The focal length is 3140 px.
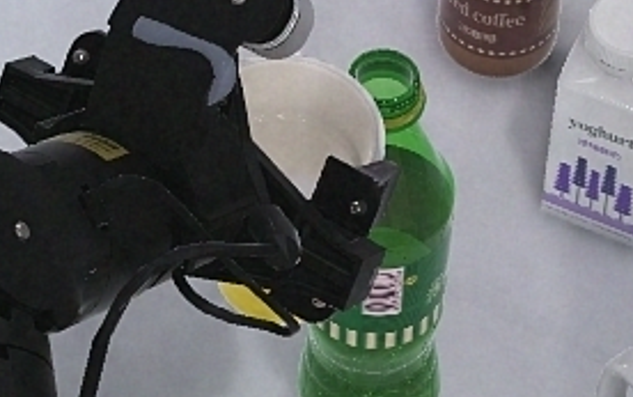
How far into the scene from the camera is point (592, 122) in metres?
1.38

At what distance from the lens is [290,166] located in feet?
3.83

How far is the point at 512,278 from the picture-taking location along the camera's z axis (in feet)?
4.68

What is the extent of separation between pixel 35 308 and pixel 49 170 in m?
0.06

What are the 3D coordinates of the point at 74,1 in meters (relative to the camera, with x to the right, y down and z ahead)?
(-0.117, -0.095, 1.514)

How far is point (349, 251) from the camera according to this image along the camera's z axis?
40.07 inches

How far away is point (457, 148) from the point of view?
1.47 meters

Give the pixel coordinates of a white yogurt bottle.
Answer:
(597,99)

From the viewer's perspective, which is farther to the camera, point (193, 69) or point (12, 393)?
point (193, 69)

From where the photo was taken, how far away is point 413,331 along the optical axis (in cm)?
128.5

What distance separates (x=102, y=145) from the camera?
980mm

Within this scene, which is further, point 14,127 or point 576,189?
point 576,189

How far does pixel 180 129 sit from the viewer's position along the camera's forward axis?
0.98 m

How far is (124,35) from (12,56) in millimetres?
515

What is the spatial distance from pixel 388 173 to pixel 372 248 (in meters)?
0.06

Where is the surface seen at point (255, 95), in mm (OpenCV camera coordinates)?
(-22, -37, 1139)

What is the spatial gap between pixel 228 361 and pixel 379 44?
19.3 cm

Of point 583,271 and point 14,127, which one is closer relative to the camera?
point 14,127
